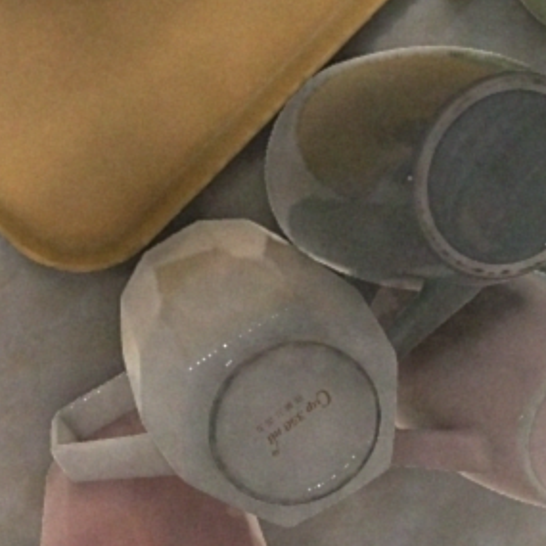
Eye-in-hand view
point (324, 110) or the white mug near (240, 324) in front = The white mug near (240, 324)
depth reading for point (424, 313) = 219 millimeters
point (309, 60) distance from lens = 267 millimeters
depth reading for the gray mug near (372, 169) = 199 millimeters
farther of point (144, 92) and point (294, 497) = Point (144, 92)
